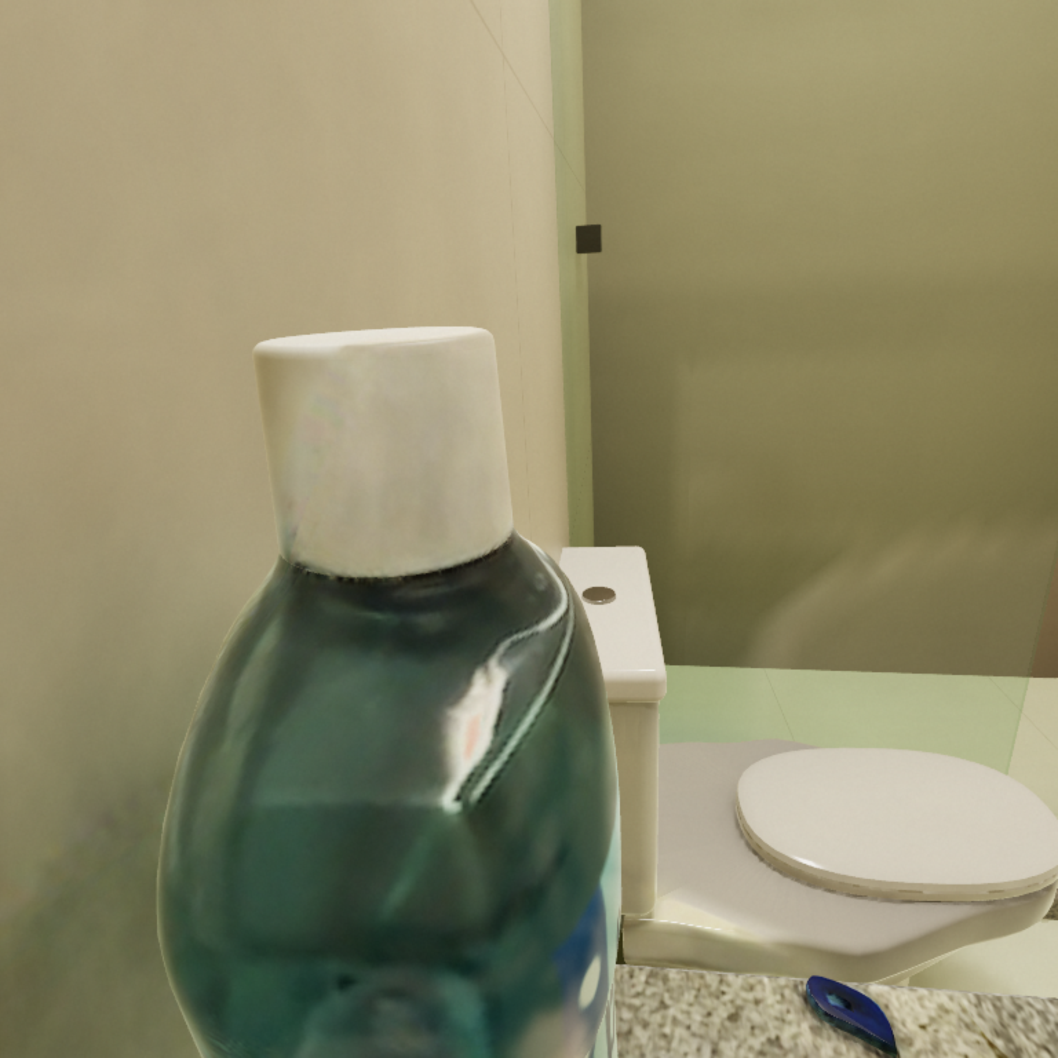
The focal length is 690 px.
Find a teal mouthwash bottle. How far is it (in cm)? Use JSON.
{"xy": [376, 920], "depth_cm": 8.8}
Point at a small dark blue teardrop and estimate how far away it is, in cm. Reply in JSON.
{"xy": [825, 1000], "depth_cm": 25.1}
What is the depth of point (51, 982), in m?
0.119
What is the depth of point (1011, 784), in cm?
96.9
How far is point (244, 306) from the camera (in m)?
0.179
